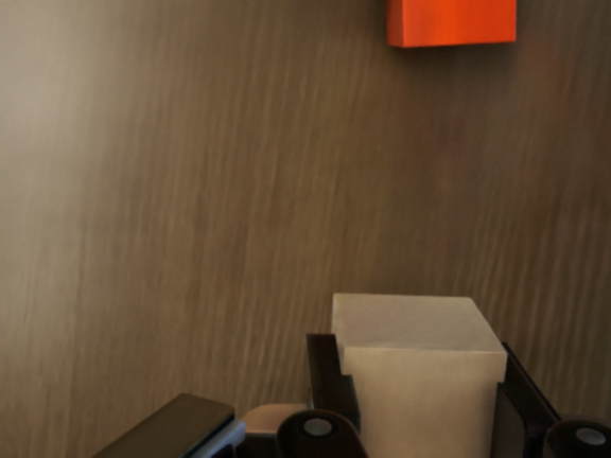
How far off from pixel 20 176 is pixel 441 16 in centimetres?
13.1

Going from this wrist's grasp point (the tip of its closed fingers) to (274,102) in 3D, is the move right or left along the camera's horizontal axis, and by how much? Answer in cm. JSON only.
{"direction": "left", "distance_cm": 2.9}

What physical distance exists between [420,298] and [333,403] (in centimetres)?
4.4

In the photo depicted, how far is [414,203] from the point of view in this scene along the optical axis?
25.0 centimetres

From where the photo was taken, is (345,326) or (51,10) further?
(51,10)

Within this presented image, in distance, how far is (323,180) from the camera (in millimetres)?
247

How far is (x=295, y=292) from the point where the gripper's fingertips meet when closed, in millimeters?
90

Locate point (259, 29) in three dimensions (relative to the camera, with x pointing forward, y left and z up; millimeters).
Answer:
(235, 13, 58)

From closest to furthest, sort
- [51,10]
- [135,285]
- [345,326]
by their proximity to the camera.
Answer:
[345,326]
[51,10]
[135,285]

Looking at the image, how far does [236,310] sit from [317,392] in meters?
0.120

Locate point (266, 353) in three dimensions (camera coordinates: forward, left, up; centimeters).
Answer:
(26.0, 1.2, -4.0)

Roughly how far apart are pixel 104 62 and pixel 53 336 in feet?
0.288

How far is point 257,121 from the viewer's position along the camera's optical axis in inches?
9.51

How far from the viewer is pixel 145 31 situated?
23.4 centimetres

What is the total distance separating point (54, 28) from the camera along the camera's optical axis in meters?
0.232

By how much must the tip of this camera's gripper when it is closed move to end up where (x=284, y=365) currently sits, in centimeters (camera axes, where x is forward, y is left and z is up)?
(9.2, 2.6, -1.2)

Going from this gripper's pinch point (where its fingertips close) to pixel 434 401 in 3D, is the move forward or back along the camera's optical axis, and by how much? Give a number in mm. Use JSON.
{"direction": "back", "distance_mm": 22}

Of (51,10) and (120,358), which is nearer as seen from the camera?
(51,10)

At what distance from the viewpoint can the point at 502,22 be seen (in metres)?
0.209

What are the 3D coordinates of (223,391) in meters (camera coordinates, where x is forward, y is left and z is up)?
(0.262, 0.027, -0.053)

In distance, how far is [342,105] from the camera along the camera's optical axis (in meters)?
0.242

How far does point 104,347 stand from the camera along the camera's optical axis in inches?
10.10

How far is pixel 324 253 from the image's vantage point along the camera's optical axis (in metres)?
0.253

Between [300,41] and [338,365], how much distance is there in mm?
119

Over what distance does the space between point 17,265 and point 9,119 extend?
4.5cm

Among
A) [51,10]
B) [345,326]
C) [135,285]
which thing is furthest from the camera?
[135,285]

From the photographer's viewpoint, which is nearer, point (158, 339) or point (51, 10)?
point (51, 10)
